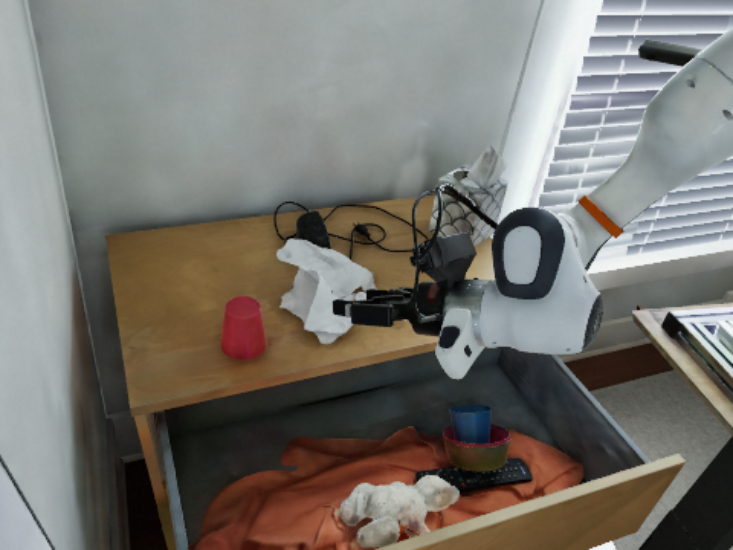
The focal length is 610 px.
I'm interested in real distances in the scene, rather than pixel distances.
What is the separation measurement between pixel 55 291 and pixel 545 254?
0.722m

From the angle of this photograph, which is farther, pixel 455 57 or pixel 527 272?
pixel 455 57

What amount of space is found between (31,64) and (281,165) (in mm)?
524

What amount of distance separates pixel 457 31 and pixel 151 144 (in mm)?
671

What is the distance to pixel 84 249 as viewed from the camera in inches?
50.62

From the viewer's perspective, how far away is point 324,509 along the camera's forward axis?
97.4 centimetres

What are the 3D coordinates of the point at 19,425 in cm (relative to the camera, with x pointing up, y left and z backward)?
(-14.2, 32.9, -56.3)

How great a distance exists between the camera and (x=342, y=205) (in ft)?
4.609

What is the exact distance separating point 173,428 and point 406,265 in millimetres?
554

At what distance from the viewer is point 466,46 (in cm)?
131.1

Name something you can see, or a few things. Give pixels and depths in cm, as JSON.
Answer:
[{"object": "white plush toy", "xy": [379, 497], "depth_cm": 92.9}, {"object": "green bowl", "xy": [461, 456], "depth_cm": 107.3}, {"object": "large crumpled white sheet", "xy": [315, 265], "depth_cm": 116.0}, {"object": "red plastic cup", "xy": [248, 341], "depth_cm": 97.4}]

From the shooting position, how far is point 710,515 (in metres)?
1.143

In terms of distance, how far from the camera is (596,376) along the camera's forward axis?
7.004 ft

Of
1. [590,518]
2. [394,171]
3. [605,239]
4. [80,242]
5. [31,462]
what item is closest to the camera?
[31,462]

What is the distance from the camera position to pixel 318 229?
4.109 ft

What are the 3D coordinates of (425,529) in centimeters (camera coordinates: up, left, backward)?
(-39.8, -9.2, -96.0)

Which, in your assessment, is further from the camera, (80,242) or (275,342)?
(80,242)

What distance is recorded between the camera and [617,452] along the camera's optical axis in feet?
3.504
